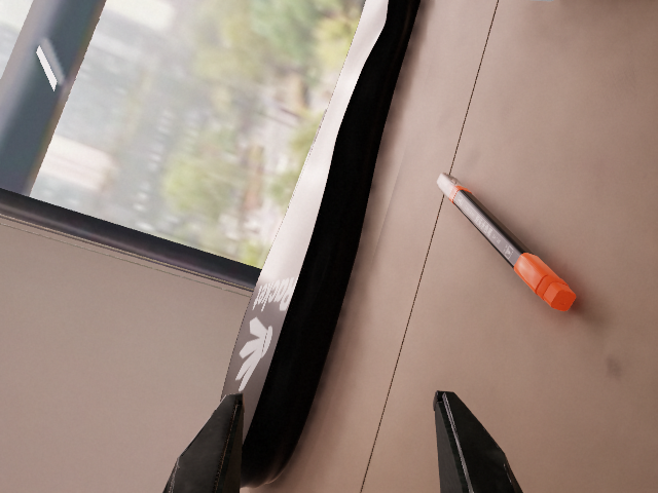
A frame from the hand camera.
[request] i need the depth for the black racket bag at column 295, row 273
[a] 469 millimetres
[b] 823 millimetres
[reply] [a]
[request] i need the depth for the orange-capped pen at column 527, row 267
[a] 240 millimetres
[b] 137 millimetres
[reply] [a]
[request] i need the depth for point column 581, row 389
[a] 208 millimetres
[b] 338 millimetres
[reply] [a]
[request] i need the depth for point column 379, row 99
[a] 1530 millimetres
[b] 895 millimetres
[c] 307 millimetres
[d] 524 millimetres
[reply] [d]
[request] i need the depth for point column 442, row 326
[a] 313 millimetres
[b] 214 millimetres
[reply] [a]
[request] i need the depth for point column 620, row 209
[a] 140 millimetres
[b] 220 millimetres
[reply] [b]
